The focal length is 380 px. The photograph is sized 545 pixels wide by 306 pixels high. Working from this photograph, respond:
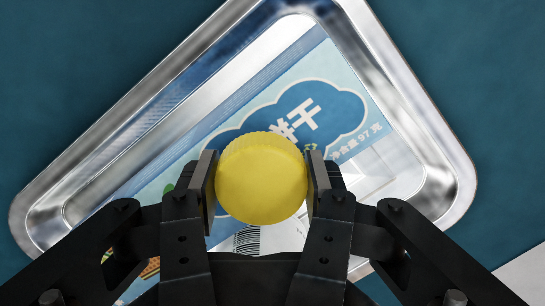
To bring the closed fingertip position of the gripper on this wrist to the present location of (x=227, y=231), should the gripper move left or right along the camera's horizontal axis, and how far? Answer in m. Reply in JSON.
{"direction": "left", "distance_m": 0.020}

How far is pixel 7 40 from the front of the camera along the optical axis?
21.0 cm

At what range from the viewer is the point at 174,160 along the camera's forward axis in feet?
0.63

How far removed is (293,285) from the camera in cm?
8.6

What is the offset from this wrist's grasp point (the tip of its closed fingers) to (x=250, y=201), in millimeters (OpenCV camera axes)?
(-5, 12, -10)

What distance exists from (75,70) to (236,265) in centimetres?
17.2

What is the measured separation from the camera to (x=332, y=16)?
0.632 feet

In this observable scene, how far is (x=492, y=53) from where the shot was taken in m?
0.21

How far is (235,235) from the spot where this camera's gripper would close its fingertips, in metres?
0.07

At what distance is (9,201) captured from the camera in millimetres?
257

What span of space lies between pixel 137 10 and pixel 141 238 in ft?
0.43

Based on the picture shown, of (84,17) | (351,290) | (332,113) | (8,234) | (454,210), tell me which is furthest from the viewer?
(8,234)

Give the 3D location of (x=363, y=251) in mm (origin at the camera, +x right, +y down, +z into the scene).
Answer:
(32, 34, 132)

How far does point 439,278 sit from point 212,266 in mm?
61

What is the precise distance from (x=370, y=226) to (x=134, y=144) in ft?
0.54

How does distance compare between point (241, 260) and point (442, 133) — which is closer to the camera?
point (241, 260)

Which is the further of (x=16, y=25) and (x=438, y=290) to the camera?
(x=16, y=25)

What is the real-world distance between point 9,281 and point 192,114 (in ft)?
0.47

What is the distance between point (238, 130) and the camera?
18.2cm

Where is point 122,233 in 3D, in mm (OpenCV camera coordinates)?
(-48, 25, 120)

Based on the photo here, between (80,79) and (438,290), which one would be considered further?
(80,79)

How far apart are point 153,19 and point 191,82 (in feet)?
0.13

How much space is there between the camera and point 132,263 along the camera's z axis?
131 mm

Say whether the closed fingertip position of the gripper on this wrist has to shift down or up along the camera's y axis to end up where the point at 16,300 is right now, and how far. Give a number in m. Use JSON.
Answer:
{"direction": "down", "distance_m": 0.026}

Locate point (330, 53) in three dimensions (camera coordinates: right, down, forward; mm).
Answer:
(25, -43, 166)

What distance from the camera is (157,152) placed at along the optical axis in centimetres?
23.8

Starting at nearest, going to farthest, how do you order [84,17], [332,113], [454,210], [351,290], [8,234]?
[351,290] → [332,113] → [84,17] → [454,210] → [8,234]
